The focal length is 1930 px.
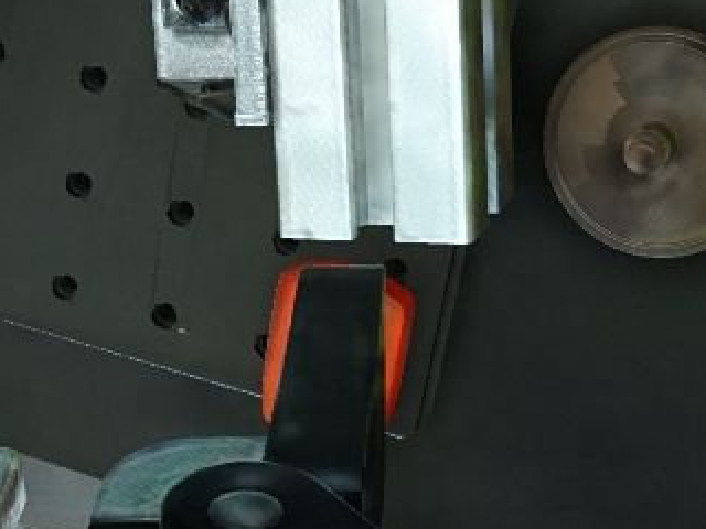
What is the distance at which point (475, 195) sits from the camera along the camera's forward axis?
0.378m

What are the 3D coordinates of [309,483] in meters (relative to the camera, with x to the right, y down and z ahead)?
(-0.003, 0.014, 0.124)

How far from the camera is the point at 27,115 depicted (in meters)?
0.442

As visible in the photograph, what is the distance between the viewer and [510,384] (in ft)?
1.439

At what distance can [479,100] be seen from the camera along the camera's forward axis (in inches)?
14.90

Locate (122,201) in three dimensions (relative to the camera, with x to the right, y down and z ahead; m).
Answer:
(-0.052, -0.014, 0.441)

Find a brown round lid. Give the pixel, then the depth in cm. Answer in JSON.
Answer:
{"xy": [689, 115], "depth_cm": 39.9}

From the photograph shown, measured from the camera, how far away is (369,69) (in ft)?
1.264

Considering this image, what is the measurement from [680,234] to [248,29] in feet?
0.338

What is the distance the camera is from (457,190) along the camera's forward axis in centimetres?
37.4

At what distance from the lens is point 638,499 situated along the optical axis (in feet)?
1.434

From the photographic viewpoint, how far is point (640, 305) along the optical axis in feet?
1.392
